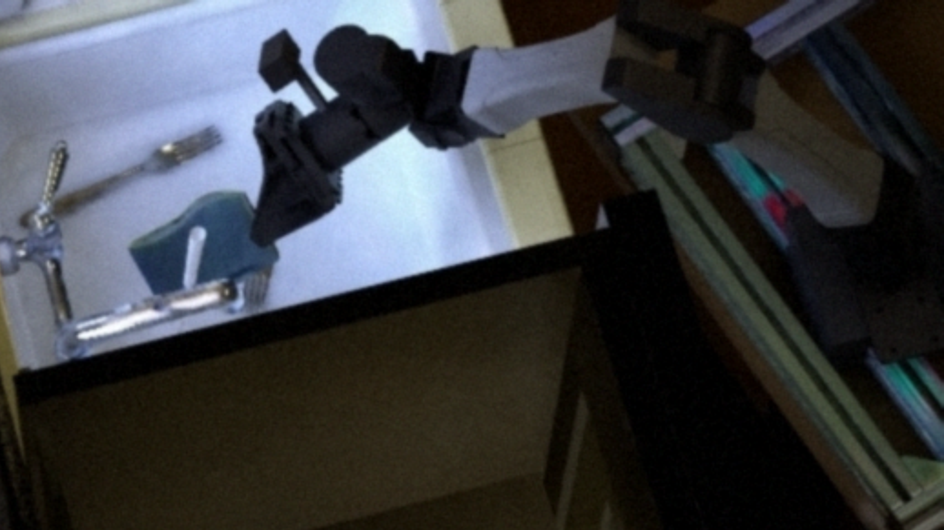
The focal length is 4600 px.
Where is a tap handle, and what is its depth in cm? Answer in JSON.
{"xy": [46, 221], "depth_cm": 400.5}
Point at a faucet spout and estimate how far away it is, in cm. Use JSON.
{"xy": [223, 297], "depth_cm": 397.2}
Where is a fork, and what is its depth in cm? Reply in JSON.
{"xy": [68, 201], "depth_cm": 439.0}
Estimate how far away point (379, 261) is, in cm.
439.1
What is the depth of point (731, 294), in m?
4.239
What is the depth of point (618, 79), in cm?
388.3
